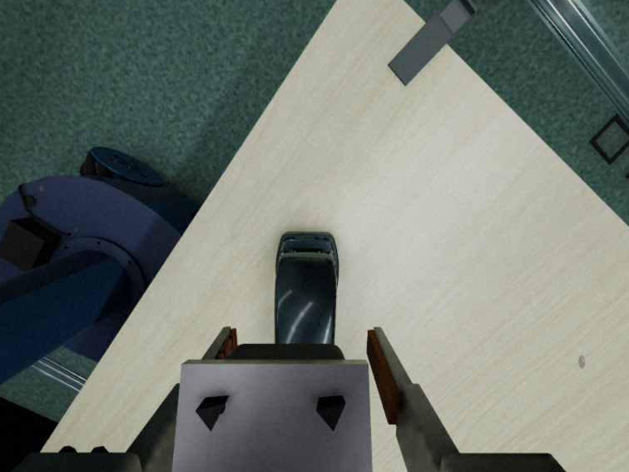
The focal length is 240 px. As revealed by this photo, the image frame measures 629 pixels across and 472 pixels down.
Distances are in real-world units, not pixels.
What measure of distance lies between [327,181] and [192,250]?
13.1 cm

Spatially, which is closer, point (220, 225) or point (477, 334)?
point (220, 225)

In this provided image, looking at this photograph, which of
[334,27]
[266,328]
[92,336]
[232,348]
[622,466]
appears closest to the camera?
[232,348]

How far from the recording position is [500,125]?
18.6 cm

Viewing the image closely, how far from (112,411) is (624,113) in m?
1.45

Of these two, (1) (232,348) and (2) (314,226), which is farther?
(2) (314,226)

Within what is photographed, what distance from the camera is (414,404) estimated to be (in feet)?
0.25

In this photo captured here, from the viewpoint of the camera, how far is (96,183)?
57.9 centimetres

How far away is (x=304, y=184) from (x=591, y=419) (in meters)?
0.39

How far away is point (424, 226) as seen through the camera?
205mm

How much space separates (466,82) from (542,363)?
272 mm

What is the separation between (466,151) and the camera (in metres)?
0.19

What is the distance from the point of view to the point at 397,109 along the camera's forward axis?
18.2 cm

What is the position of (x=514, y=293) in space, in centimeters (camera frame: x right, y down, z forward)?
(18.2, 5.2, 22.0)

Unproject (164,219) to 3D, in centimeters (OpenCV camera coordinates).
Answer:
(-38.0, -4.3, 60.3)

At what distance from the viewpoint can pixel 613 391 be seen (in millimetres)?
248

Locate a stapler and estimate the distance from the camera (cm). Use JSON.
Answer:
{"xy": [300, 260], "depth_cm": 16.8}

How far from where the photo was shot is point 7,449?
3.133 feet
